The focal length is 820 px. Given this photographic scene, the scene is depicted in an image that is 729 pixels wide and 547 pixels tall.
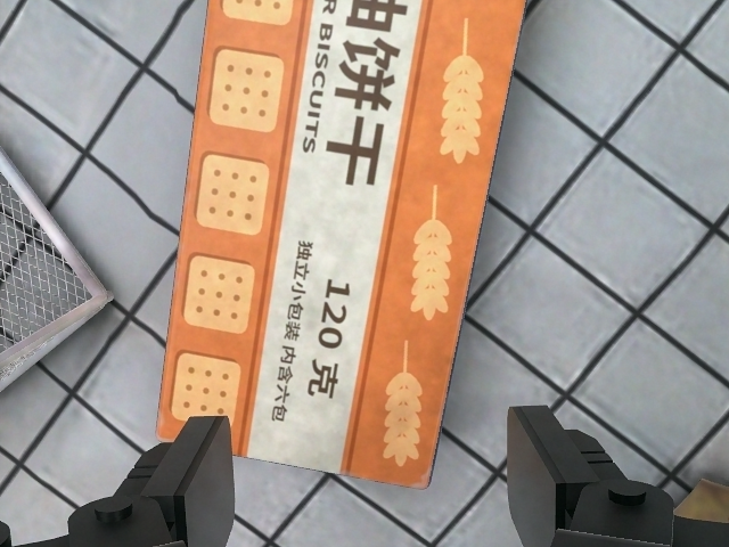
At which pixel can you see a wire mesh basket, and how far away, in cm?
(74, 318), 27.9 cm

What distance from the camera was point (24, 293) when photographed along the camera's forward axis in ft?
0.976

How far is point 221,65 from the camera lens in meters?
0.235

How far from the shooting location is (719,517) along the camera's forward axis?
0.273 metres

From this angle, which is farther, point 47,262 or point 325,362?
point 47,262

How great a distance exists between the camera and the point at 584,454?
0.453ft

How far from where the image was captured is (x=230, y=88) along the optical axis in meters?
0.236

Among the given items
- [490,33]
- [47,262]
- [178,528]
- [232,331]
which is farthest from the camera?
[47,262]

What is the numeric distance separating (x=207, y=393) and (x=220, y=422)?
0.346ft

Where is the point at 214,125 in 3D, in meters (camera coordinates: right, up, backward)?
(-0.043, 0.043, -0.238)

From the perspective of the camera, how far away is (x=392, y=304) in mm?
242

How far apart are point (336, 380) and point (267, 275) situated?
3.8 centimetres

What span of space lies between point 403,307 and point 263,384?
4.9cm

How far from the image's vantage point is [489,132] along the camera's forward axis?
0.231 metres

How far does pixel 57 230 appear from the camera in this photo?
291 millimetres

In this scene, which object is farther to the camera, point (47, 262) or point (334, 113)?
point (47, 262)

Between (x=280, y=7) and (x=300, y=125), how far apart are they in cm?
3.3

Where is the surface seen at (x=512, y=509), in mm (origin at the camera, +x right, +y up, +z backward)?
(28, -44, -154)
